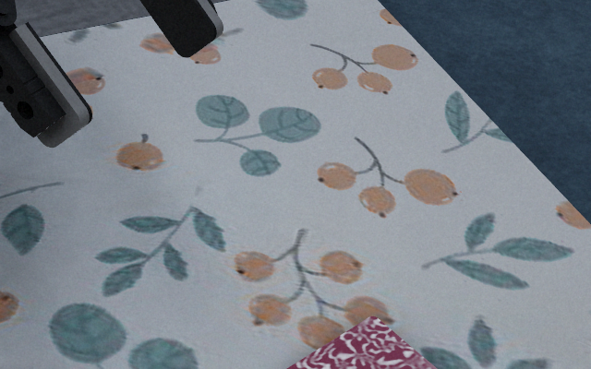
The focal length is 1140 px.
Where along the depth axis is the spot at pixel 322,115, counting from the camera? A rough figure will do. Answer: 26 inches
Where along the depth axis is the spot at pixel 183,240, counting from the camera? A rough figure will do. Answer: 22 inches
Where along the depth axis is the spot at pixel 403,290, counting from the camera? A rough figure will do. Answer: 22 inches
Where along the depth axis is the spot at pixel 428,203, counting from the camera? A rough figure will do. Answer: 24 inches
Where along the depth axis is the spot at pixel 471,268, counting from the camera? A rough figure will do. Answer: 22 inches
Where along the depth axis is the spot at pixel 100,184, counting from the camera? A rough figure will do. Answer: 23 inches
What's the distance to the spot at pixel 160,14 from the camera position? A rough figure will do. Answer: 17 inches
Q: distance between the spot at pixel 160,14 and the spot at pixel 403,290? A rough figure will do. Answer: 8 inches
